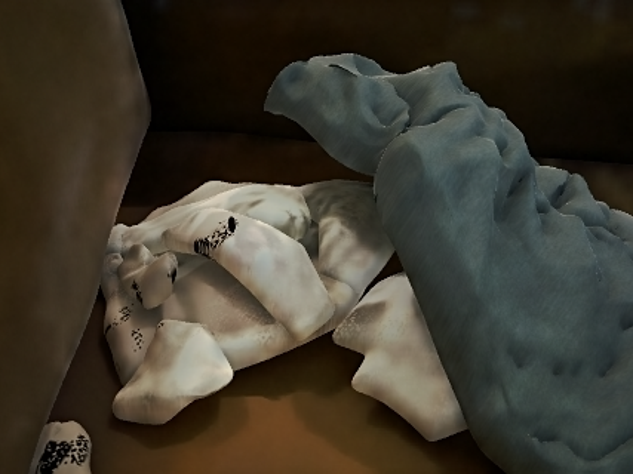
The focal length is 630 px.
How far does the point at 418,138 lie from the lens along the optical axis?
1.178 ft

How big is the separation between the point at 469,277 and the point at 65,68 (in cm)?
26.1

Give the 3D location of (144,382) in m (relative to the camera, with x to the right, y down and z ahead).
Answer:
(-0.101, 0.086, 0.374)

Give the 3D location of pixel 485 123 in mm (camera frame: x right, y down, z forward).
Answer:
(104, -70, 388)

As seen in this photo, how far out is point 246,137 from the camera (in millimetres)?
610

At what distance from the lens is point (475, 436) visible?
344mm

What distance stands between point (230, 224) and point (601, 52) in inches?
14.91

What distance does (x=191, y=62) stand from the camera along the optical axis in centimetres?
57.1

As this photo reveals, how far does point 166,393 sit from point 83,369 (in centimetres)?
7.3

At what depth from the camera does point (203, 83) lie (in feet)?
1.914

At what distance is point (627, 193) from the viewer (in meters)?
0.584

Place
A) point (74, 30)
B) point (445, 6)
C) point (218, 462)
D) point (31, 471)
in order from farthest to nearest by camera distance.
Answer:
1. point (445, 6)
2. point (74, 30)
3. point (218, 462)
4. point (31, 471)

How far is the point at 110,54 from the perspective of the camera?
447 mm

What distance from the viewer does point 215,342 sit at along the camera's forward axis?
389 millimetres

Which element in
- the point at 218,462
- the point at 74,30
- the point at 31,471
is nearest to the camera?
the point at 31,471

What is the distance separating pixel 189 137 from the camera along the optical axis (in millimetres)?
605

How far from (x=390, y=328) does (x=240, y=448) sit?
0.369ft

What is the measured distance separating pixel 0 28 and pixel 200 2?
0.255 m

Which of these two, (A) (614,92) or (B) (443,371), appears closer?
(B) (443,371)

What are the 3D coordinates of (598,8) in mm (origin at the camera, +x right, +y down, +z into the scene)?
(238, -194, 531)

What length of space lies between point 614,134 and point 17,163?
1.751 ft

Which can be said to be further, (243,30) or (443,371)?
(243,30)
